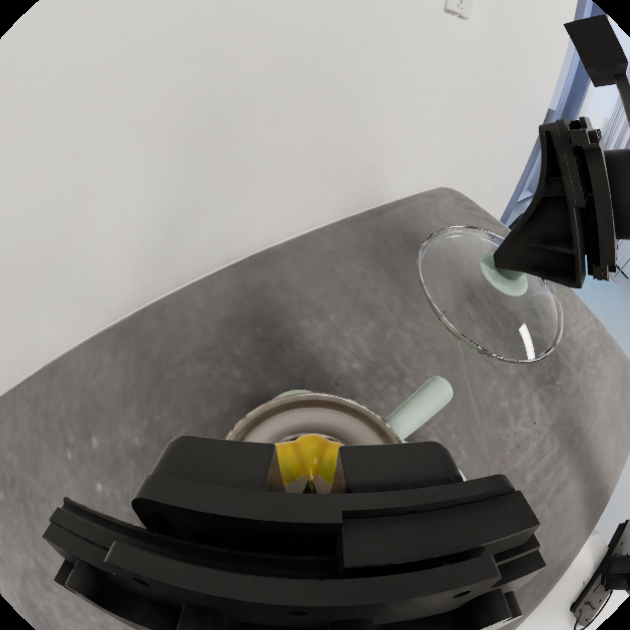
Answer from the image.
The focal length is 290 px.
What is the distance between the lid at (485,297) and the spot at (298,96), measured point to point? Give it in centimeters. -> Somewhere around 36.6 centimeters.
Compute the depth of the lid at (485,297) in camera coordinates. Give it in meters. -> Looks like 0.198 meters.
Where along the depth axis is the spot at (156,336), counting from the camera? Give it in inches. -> 16.6 inches, roughly.
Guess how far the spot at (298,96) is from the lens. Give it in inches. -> 13.2 inches or so.
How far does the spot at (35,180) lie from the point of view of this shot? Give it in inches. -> It's 8.0 inches away.
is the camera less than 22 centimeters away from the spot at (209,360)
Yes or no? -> no
